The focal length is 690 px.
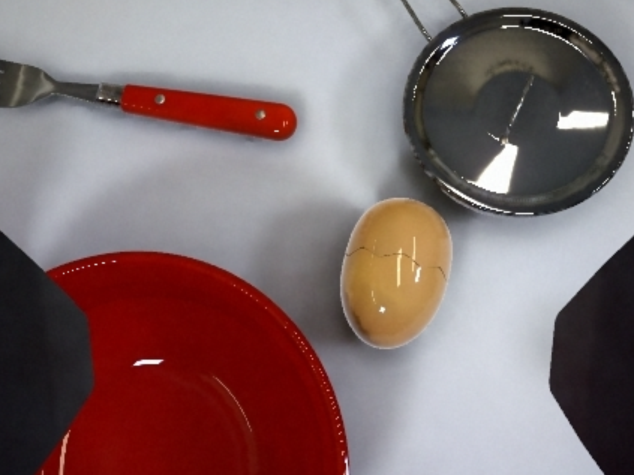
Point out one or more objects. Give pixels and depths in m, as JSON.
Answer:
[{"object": "light brown egg", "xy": [379, 312], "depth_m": 0.268}, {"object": "lid", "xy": [540, 110], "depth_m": 0.296}, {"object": "fork", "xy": [192, 108], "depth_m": 0.328}]

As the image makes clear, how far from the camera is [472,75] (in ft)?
1.00

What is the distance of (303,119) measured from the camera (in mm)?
336

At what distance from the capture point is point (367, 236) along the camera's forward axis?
27.5 cm

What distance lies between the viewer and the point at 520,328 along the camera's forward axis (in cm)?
30.1

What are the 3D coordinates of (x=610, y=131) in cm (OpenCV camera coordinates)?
(12.6, -4.6, 29.3)

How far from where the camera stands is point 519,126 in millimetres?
295

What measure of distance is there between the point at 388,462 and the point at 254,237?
11.6 cm

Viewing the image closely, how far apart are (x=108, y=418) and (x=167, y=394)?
0.03 metres

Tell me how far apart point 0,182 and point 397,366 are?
0.695ft

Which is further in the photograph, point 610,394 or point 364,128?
point 364,128

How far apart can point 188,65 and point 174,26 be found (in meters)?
0.02

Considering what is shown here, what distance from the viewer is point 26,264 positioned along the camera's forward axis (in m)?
0.08

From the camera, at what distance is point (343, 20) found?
34.8 centimetres

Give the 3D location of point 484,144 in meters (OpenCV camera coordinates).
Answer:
(0.072, -0.040, 0.295)

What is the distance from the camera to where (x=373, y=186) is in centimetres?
32.4

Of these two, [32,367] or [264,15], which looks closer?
[32,367]
